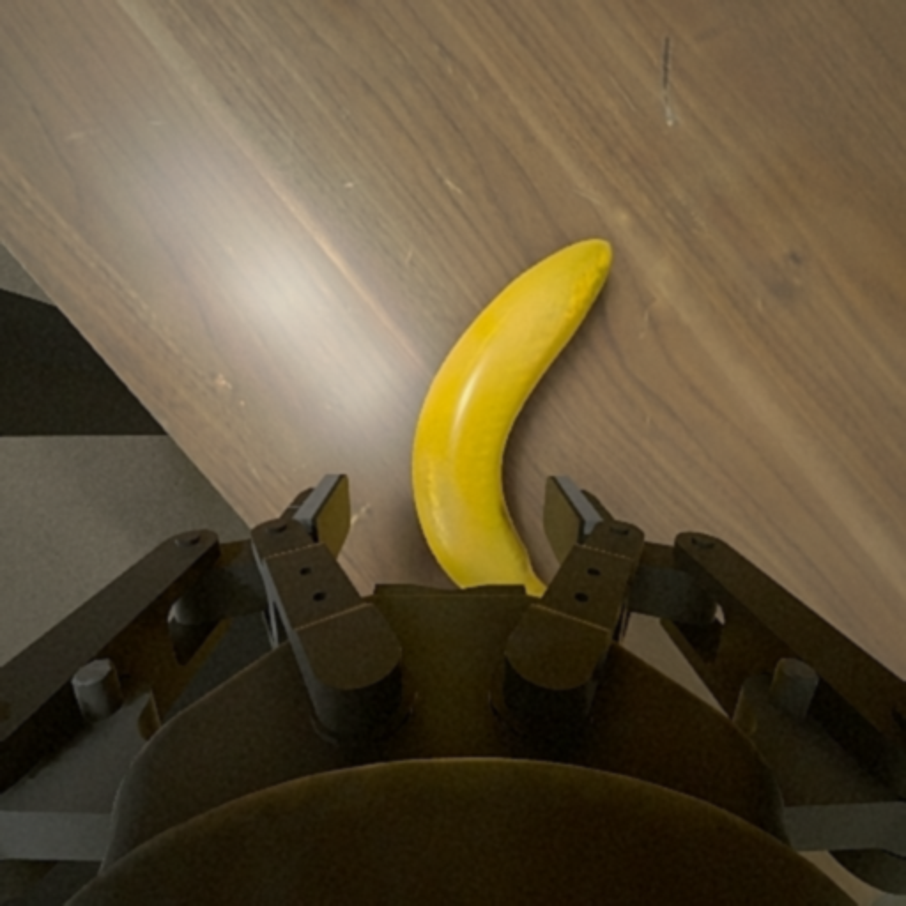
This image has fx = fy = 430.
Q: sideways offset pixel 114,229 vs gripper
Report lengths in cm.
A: 14.8 centimeters left
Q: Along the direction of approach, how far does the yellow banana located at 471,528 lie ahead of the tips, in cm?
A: 0.8 centimeters
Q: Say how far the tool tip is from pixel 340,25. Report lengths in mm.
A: 213 millimeters
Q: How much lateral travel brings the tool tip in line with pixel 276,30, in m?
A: 0.074 meters left
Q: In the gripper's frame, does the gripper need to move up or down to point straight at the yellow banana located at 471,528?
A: down
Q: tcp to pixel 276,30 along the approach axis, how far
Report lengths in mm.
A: 97 millimeters
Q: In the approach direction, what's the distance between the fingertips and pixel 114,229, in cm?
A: 7.5 centimeters
